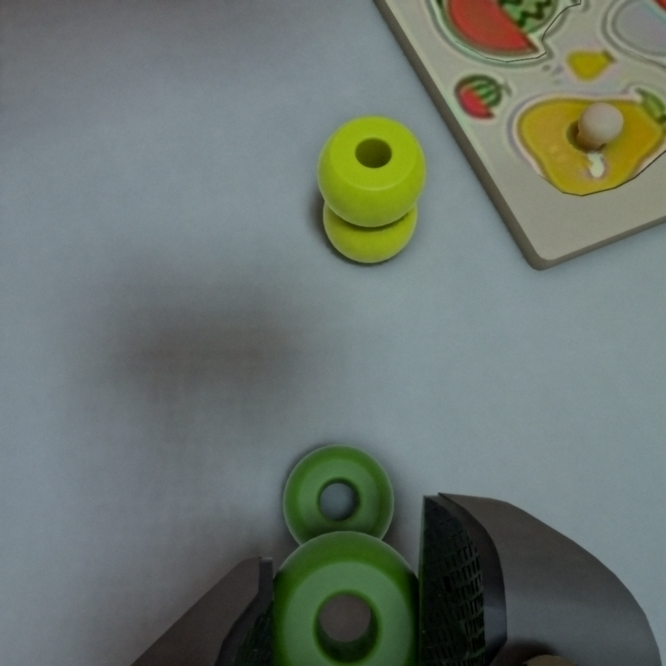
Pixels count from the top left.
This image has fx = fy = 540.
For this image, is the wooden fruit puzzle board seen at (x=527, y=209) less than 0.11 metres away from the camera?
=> nope
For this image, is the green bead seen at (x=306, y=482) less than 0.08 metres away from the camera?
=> nope
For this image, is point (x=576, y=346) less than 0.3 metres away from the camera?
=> yep
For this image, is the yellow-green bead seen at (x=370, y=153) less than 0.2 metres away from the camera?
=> yep
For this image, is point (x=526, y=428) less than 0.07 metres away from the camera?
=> nope
